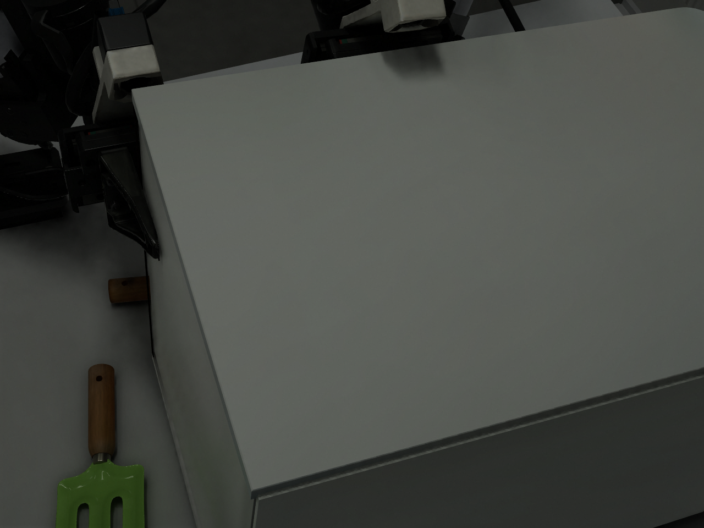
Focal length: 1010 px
<question>Taking 40 inches as the threshold, is the surface at 640,100 beyond it from the camera? (yes/no)</question>
<answer>No.</answer>
<question>Can you tell how far the surface at 611,517 is from the camera?</question>
<answer>Roughly 28.8 inches.</answer>
<question>Please tell me the depth of the green hand fork @ 115,480 as seen from the camera.</question>
<answer>Roughly 31.6 inches.</answer>
